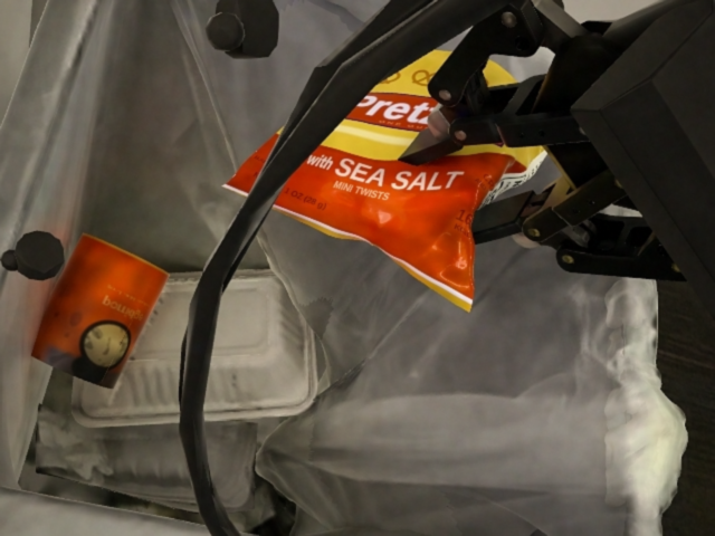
Of the orange cylindrical container @ (97, 351) and the spot at pixel (578, 422), which has the smaller depth? The spot at pixel (578, 422).
How far is the spot at pixel (389, 154) from where the picture was taken? Roughly is fine. 38 cm.
Compute the depth of the spot at pixel (570, 98) in camera coordinates. Roughly is fine. 31 cm.
Looking from the camera, how much further away is the spot at pixel (74, 432) than the spot at pixel (484, 204)? Roughly is fine. 40 cm.
Camera distance of the spot at pixel (260, 346)? Roughly is fine. 75 cm.
What's the length of the vector from the spot at pixel (299, 433) to the orange cylindrical container @ (97, 351)? Roughly is fine. 22 cm.
